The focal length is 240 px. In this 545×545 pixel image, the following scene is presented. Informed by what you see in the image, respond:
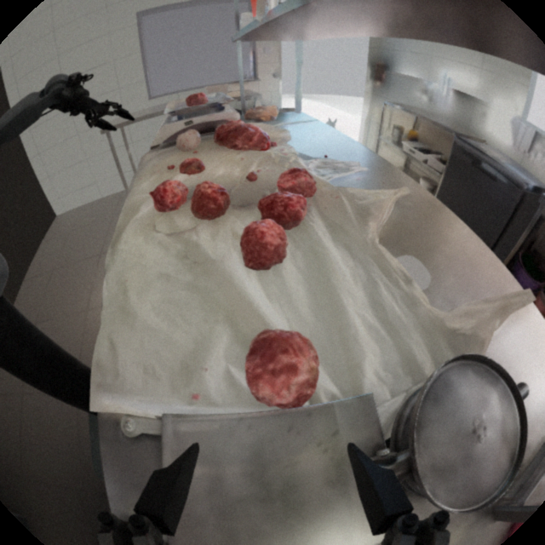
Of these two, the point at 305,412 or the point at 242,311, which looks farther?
the point at 242,311

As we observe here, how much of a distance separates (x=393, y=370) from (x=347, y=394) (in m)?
0.064

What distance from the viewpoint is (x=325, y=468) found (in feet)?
0.516

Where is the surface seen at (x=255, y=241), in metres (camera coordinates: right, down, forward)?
(-0.023, -0.041, 0.318)

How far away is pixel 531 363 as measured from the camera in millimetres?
211

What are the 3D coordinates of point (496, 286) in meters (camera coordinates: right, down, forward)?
(0.408, 0.026, 0.315)

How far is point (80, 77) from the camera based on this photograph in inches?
14.34

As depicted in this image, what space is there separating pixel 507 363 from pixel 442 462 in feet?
0.760

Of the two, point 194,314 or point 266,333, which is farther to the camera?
point 194,314

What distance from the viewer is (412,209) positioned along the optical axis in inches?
18.16

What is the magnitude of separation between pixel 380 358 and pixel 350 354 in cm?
3.7

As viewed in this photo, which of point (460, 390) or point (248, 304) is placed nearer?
point (460, 390)

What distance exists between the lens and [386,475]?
0.076m

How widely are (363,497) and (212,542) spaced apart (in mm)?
152

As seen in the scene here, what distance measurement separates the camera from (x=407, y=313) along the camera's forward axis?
0.291m

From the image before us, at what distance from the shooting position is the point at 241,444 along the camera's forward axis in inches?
6.85

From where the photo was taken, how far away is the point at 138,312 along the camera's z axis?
301 mm

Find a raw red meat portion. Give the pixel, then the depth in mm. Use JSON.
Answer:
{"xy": [273, 357], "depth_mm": 213}

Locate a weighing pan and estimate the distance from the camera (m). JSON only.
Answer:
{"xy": [177, 108], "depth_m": 0.778}
